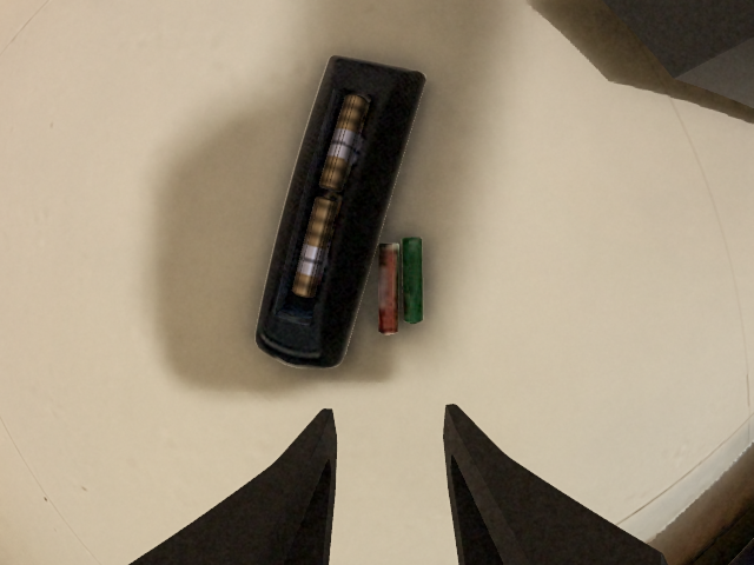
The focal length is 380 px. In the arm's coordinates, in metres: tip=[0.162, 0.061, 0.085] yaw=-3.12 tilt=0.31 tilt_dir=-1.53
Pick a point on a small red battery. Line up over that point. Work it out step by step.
Small red battery: pixel (385, 310)
Where the gripper would land: (388, 342)
Gap right in the picture ≈ -0.001 m
Gap up in the picture ≈ 0.019 m
Picture right, in the arm's axes = (cos(yaw), sin(yaw)) = (cos(-3.12), sin(-3.12)) = (-1.000, -0.022)
Picture up, in the arm's axes = (-sin(yaw), cos(yaw)) = (0.022, -1.000)
Move = gap right * picture right + gap up * picture up = -0.001 * (-1.000, -0.022) + 0.019 * (0.022, -1.000) = (0.001, -0.019) m
Target = tip + move = (0.162, 0.061) + (0.001, -0.019) = (0.163, 0.042) m
Distance to move = sqrt(0.001^2 + (-0.019)^2) = 0.019 m
Lined up already (within 0.02 m)? 0.019 < 0.02, so yes
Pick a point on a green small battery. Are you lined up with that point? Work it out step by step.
Green small battery: pixel (411, 274)
Where the gripper would land: (388, 342)
Gap right in the picture ≈ 0.013 m
Gap up in the picture ≈ 0.036 m
Picture right, in the arm's axes = (cos(yaw), sin(yaw)) = (cos(-3.12), sin(-3.12)) = (-1.000, -0.022)
Picture up, in the arm's axes = (-sin(yaw), cos(yaw)) = (0.022, -1.000)
Move = gap right * picture right + gap up * picture up = 0.013 * (-1.000, -0.022) + 0.036 * (0.022, -1.000) = (-0.012, -0.036) m
Target = tip + move = (0.162, 0.061) + (-0.012, -0.036) = (0.150, 0.025) m
Distance to move = sqrt((-0.012)^2 + (-0.036)^2) = 0.038 m
Lined up (within 0.02 m)? 0.038 >= 0.02, so no
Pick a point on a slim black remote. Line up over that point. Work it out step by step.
Slim black remote: pixel (341, 140)
Where the gripper would land: (388, 342)
Gap right in the picture ≈ -0.018 m
Gap up in the picture ≈ 0.101 m
Picture right, in the arm's axes = (cos(yaw), sin(yaw)) = (cos(-3.12), sin(-3.12)) = (-1.000, -0.022)
Picture up, in the arm's axes = (-sin(yaw), cos(yaw)) = (0.022, -1.000)
Move = gap right * picture right + gap up * picture up = -0.018 * (-1.000, -0.022) + 0.101 * (0.022, -1.000) = (0.020, -0.101) m
Target = tip + move = (0.162, 0.061) + (0.020, -0.101) = (0.182, -0.040) m
Distance to move = sqrt(0.020^2 + (-0.101)^2) = 0.103 m
Lined up already (within 0.02 m)? 0.103 >= 0.02, so no
